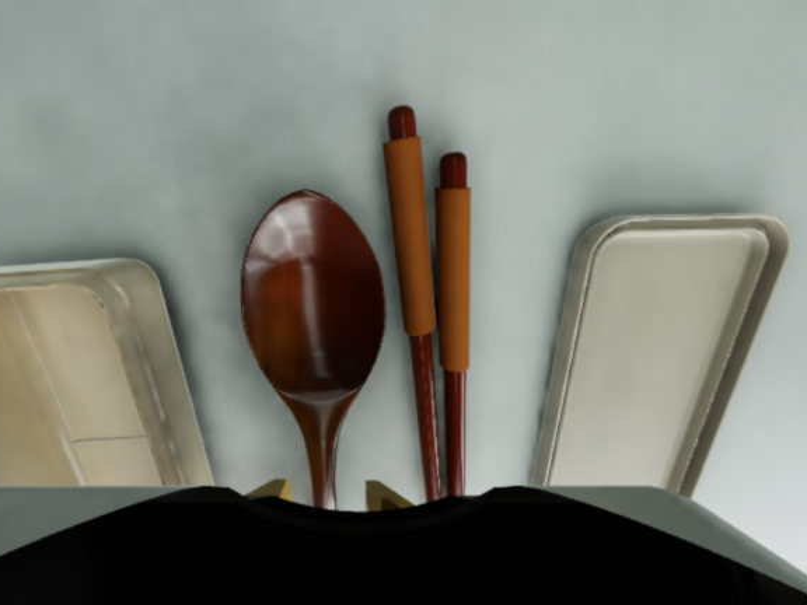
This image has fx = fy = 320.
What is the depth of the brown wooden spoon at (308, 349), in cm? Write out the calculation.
Real span ~ 3.7 cm
Edge pixels: (251, 349), (379, 349)
Span in the image = 379 - 251 = 128 px
Distance from the camera = focal length * real span / span in the image = 320 * 3.7 / 128 = 9.2 cm
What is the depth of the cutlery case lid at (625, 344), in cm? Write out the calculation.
Real span ~ 5.8 cm
Edge pixels: (559, 333), (745, 366)
Span in the image = sqrt((745 - 559)**2 + (366 - 333)**2) = 189 px
Distance from the camera = focal length * real span / span in the image = 320 * 5.8 / 189 = 9.8 cm
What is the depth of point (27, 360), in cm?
10.1
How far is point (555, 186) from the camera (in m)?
0.090
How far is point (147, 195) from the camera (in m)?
0.090
